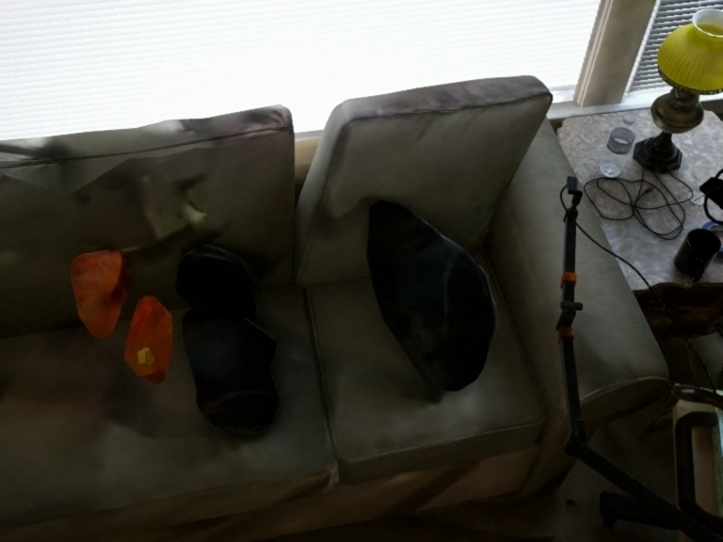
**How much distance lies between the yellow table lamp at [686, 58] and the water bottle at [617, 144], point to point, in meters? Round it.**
Approx. 0.3m.

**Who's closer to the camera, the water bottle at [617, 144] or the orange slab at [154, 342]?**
The orange slab.

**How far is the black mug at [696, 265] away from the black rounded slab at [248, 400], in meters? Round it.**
Approx. 1.1m.

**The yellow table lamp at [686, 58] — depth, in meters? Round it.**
Approx. 1.7m.

